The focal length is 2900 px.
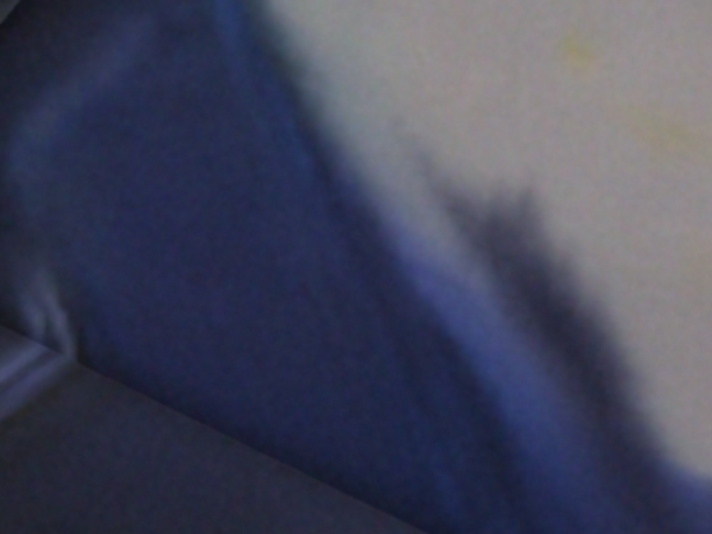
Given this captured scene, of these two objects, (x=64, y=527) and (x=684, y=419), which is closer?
(x=684, y=419)

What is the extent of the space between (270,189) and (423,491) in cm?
3.6

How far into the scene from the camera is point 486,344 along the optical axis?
11.34 inches

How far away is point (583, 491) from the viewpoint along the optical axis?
290mm

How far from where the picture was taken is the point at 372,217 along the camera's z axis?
0.289 meters

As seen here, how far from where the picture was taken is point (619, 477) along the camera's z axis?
0.286 m

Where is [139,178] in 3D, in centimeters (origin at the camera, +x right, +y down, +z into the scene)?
(-2.3, -0.9, 30.5)

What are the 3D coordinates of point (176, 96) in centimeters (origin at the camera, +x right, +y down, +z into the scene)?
(-1.8, -1.7, 29.6)

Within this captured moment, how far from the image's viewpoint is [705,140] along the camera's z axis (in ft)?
0.862

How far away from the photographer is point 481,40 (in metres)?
0.272

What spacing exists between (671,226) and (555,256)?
0.046 ft

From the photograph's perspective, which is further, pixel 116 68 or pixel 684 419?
pixel 116 68

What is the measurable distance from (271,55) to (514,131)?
2.8 cm

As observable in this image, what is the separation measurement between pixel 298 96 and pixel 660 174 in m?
0.040

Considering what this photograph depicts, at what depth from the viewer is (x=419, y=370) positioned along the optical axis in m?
0.295

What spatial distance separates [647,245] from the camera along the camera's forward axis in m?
0.272

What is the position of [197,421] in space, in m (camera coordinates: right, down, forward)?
(-0.017, 0.017, 0.316)

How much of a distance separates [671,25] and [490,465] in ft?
0.188

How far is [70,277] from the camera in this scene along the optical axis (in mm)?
317

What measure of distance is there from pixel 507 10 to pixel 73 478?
0.242 feet
